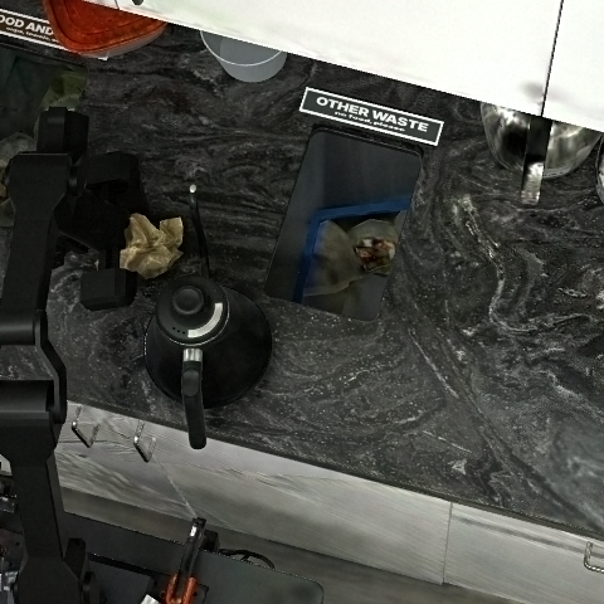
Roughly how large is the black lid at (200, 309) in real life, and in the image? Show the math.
Actual size ≈ 8.1 cm
Edges: (155, 309), (228, 309)
Apparent size = 228 - 155 = 73 px
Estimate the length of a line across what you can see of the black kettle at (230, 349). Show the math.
Actual size ≈ 14.7 cm
Edges: (161, 391), (269, 327)
Apparent size = sqrt((269 - 161)^2 + (391 - 327)^2) = 126 px
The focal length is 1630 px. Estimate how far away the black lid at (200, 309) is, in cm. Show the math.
Distance from the camera = focal length * actual size / apparent size = 1630 * 8.1 / 73 = 180.9 cm
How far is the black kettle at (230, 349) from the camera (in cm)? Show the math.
Distance from the camera = focal length * actual size / apparent size = 1630 * 14.7 / 126 = 190.2 cm
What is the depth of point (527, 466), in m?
1.94
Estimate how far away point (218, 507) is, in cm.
256.1
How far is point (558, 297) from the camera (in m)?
2.01
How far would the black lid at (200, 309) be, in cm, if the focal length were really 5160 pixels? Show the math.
Distance from the camera = focal length * actual size / apparent size = 5160 * 8.1 / 73 = 572.5 cm
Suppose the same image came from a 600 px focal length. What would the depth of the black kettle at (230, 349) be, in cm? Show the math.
Distance from the camera = focal length * actual size / apparent size = 600 * 14.7 / 126 = 70.0 cm
